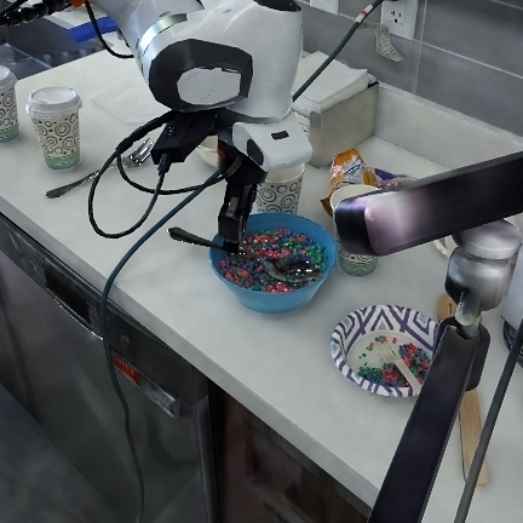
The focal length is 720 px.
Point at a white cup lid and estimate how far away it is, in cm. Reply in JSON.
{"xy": [42, 105], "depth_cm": 118.4}
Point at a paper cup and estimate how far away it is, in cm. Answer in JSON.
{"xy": [58, 136], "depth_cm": 121.7}
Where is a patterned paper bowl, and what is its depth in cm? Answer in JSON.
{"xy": [356, 342], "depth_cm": 94.3}
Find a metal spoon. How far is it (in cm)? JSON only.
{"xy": [282, 265], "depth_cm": 101.9}
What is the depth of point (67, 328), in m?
1.26
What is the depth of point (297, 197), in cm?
109.4
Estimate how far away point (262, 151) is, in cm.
80.6
